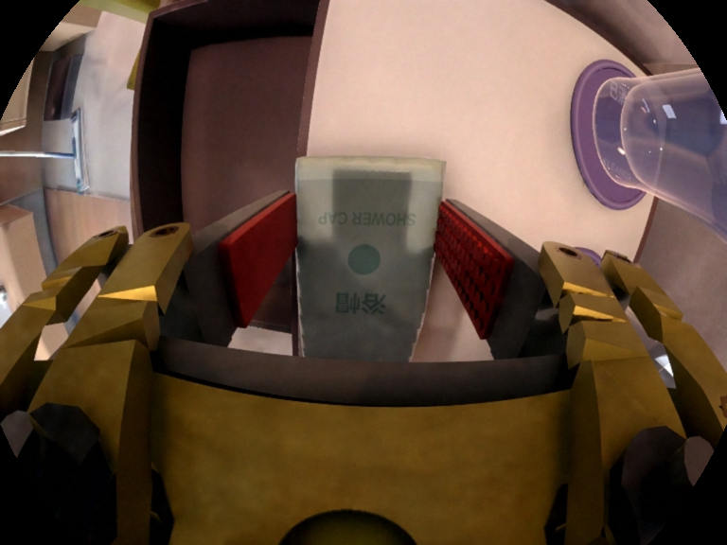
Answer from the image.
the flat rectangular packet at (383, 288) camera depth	12 centimetres
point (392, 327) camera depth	12 centimetres
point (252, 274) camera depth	6 centimetres
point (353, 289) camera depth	12 centimetres
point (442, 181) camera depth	9 centimetres
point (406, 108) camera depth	10 centimetres
